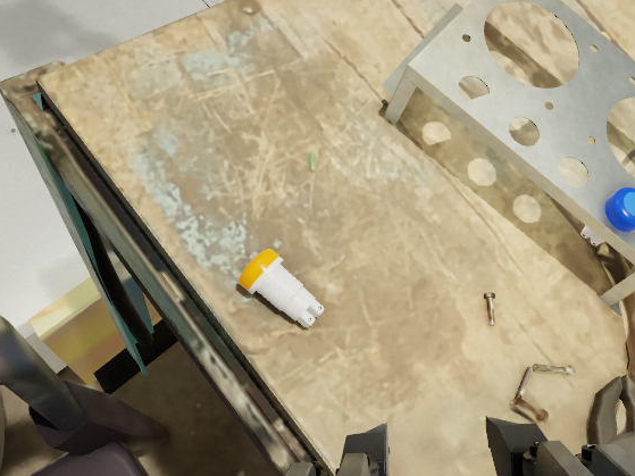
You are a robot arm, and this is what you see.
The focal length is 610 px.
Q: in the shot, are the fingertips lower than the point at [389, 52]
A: yes
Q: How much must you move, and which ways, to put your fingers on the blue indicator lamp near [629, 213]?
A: 12.9 cm right, 8.4 cm up, 14.8 cm forward
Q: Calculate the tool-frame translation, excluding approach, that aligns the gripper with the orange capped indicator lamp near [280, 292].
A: 8.0 cm left, 3.8 cm up
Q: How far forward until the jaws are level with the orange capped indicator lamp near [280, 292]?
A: 12.4 cm
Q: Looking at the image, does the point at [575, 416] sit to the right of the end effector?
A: yes
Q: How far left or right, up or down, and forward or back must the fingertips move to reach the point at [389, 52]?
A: 1.9 cm left, 20.6 cm up, 24.1 cm forward
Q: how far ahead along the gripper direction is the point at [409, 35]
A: 25.3 cm
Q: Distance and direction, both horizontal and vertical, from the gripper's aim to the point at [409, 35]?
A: 0.3 cm left, 22.2 cm up
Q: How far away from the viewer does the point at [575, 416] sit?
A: 40.0 cm
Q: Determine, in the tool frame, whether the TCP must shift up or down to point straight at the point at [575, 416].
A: down
